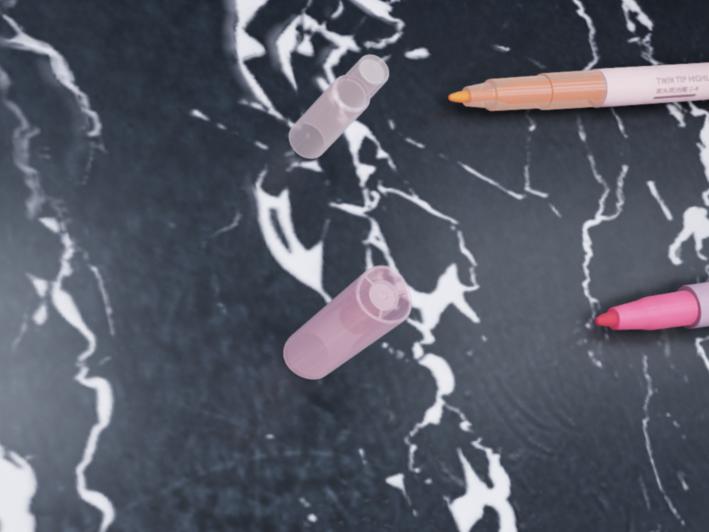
**I'd like the distance from the camera to the orange pen at 656,83. In cm, please. Just the number.**
41.5

**The translucent pink cap at 350,98 vs the point at 611,17: is the first one nearer the camera?**
yes

**In this picture, how far from the camera is the point at 508,209 in cm? Just the number.**
39.2

**The point at 267,69 is how far from the camera in cm? Just the number.**
37.6

**Kindly provide the distance between the translucent pink cap at 350,98 and the orange pen at 656,83. In cm, please. Just the number.**
10.4

**Tell me if the point at 645,340 is beyond 20 cm from the camera.**
yes

**How far back from the lens is the point at 59,281 in cm? Just the number.**
33.4

**depth of the point at 152,161
In cm, please. Just the number.**
35.4

